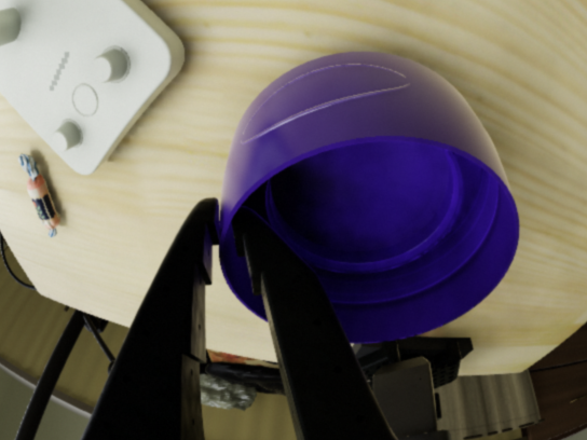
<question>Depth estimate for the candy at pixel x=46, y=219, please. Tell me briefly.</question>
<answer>138 millimeters or so.</answer>
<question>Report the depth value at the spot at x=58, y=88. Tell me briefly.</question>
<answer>Depth: 86 millimeters.</answer>
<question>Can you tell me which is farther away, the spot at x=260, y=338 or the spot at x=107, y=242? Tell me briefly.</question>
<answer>That's the spot at x=260, y=338.</answer>
